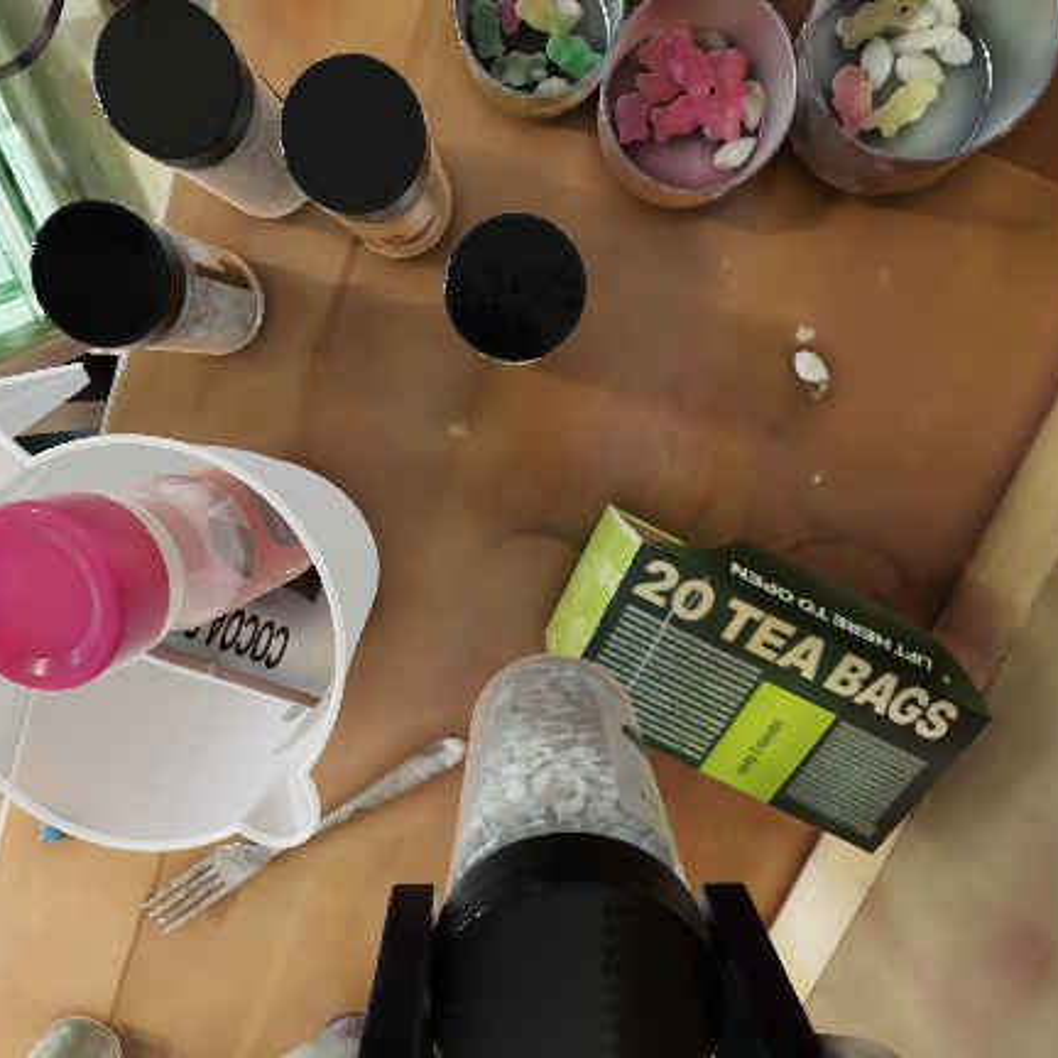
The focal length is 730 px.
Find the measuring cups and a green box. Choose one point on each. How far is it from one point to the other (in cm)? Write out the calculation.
Measuring cups: pixel (1022, 40), depth ≈ 26.3 cm
Green box: pixel (726, 664), depth ≈ 25.3 cm
Difference across the image ≈ 24.9 cm
Depth difference = 26.3 - 25.3 = 1.0 cm
Straight-line distance = sqrt(difference across the image^2 + depth difference^2) = sqrt(24.9^2 + 1.0^2) = 24.9 cm
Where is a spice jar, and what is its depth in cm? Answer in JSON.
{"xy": [579, 860], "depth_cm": 10.9}
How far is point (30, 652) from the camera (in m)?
0.194
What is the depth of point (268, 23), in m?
0.294
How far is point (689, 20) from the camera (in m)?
0.285
